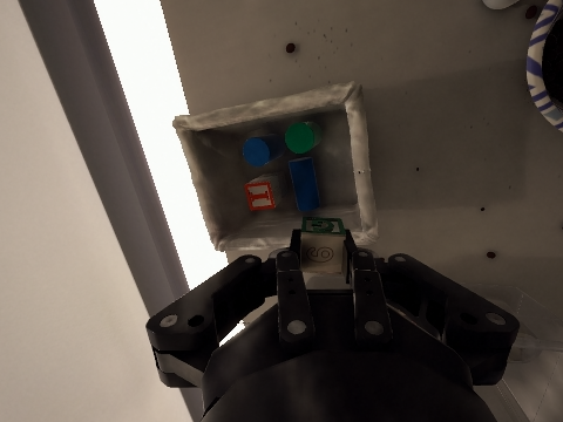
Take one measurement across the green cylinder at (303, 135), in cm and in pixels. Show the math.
Real span ≈ 2.9 cm
Endpoints: (303, 121), (303, 153)
Span in the image = 153 - 121 = 32 px
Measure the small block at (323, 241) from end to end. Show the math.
Real span ≈ 3.9 cm
Endpoints: (323, 218), (323, 273)
Span in the image = 273 - 218 = 55 px
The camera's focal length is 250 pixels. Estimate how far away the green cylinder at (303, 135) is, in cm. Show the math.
Distance from the camera = focal length × real span / span in the image = 250 × 2.9 / 32 = 22.7 cm
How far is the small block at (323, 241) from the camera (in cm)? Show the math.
Distance from the camera = focal length × real span / span in the image = 250 × 3.9 / 55 = 17.7 cm
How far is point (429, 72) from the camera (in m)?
0.258
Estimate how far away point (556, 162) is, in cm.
26.5
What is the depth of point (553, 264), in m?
0.303
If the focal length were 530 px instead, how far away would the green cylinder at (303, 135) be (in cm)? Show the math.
Distance from the camera = focal length × real span / span in the image = 530 × 2.9 / 32 = 48.0 cm
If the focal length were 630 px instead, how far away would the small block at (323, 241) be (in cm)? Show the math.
Distance from the camera = focal length × real span / span in the image = 630 × 3.9 / 55 = 44.7 cm
